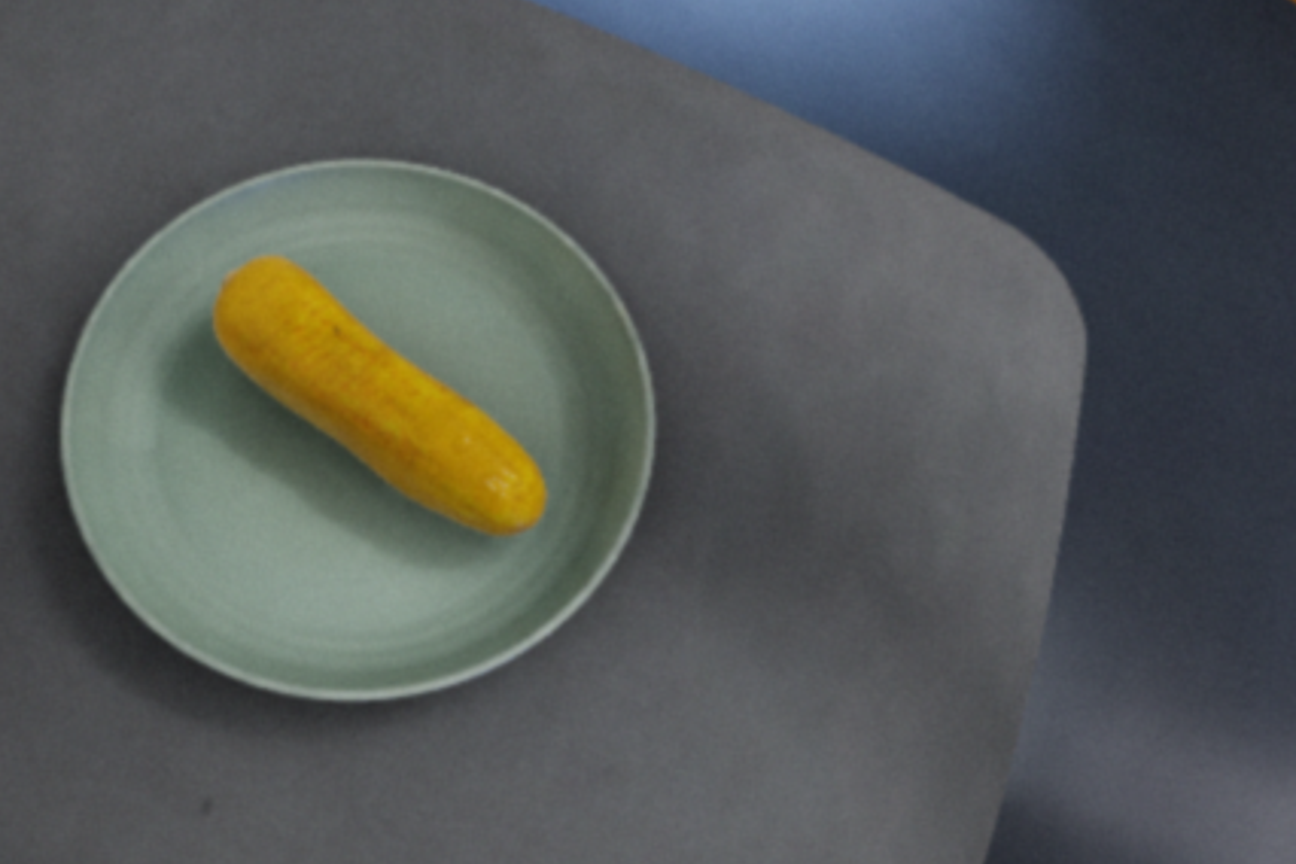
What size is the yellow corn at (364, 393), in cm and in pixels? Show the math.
True size ≈ 12.7 cm
Edges: (222, 280), (532, 526)
Size in the image = √((532 − 222)² + (526 − 280)²) = 396 px
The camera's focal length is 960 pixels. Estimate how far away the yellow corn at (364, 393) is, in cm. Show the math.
Distance = focal length × true size ÷ size in the image = 960 × 12.7 ÷ 396 = 30.8 cm
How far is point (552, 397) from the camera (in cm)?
33.7
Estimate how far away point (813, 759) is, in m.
0.293
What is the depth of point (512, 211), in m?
0.348
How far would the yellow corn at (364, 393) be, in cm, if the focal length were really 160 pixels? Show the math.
Distance = focal length × true size ÷ size in the image = 160 × 12.7 ÷ 396 = 5.1 cm
